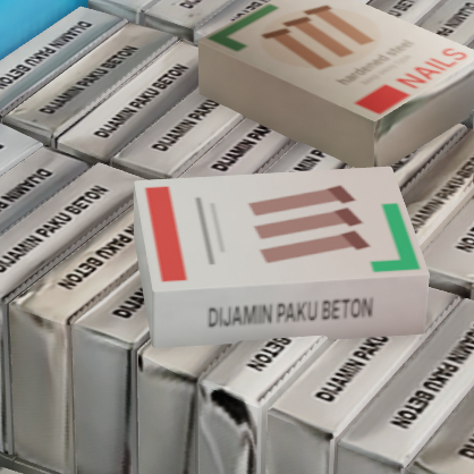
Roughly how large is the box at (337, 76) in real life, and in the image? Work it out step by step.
True size: about 9.8 cm
Edges: (220, 27), (453, 125)
Size in pixels = sqrt((453 - 220)^2 + (125 - 27)^2) = 253 px
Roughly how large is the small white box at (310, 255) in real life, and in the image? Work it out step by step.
True size: about 9.4 cm
Edges: (138, 265), (420, 249)
Size in pixels = sqrt((420 - 138)^2 + (265 - 249)^2) = 282 px
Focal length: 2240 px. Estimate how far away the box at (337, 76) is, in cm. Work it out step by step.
Distance = focal length * true size / size in pixels = 2240 * 9.8 / 253 = 86.8 cm
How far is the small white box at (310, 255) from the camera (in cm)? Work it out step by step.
Distance = focal length * true size / size in pixels = 2240 * 9.4 / 282 = 74.7 cm
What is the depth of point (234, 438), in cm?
72.2
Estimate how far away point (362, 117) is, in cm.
81.5
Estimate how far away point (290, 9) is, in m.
0.881
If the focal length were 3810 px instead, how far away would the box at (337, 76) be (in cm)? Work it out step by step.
Distance = focal length * true size / size in pixels = 3810 * 9.8 / 253 = 147.6 cm
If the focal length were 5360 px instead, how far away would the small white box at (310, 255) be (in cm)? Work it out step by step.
Distance = focal length * true size / size in pixels = 5360 * 9.4 / 282 = 178.7 cm
